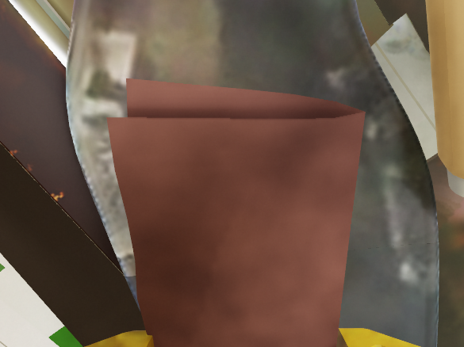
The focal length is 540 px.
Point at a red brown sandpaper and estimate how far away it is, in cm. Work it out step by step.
Location: (260, 227)
Edge pixels: (134, 257), (344, 279)
Apparent size = √((344 − 134)² + (279 − 257)²) = 211 px
Real size ≈ 3.1 cm
Depth = focal length × real size / apparent size = 540 × 3.1 / 211 = 7.9 cm
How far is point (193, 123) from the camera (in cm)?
6.5
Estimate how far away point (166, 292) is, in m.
0.083
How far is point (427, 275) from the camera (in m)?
0.128
